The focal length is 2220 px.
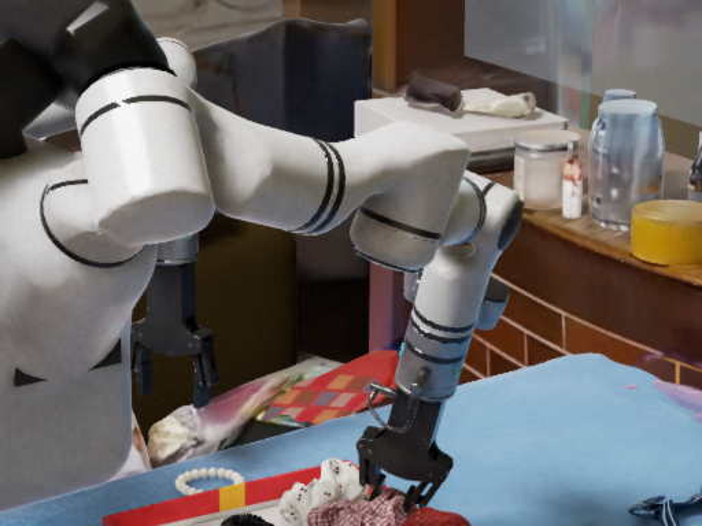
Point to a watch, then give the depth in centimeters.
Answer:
(653,510), 216.4 centimeters

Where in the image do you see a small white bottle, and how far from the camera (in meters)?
(575, 204), 2.808 meters

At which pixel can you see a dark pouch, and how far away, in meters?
(421, 88), 3.135 meters

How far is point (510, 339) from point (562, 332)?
0.144m

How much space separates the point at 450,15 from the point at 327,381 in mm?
576

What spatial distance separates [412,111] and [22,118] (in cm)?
146.9

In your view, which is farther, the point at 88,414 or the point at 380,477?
the point at 380,477

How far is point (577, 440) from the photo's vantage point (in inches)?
92.44

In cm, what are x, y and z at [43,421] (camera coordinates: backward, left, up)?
(-168.9, 23.4, -12.0)

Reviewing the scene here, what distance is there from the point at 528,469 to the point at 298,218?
2.484 feet

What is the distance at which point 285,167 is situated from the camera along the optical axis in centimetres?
157.5

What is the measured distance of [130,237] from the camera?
1.506 meters

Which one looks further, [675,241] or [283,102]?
[283,102]

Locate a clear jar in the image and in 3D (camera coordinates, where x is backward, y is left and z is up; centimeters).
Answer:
(625, 122), at (-272.4, -33.7, 17.2)

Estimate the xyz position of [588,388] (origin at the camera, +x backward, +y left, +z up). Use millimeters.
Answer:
(-2473, -265, -140)

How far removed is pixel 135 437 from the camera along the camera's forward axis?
2.850m

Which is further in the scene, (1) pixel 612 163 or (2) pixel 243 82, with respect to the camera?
(2) pixel 243 82

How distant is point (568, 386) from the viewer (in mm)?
2477

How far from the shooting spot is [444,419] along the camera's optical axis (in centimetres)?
239.7

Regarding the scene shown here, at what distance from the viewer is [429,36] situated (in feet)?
10.558

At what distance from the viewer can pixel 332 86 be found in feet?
10.727

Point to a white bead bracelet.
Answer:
(240, 478)
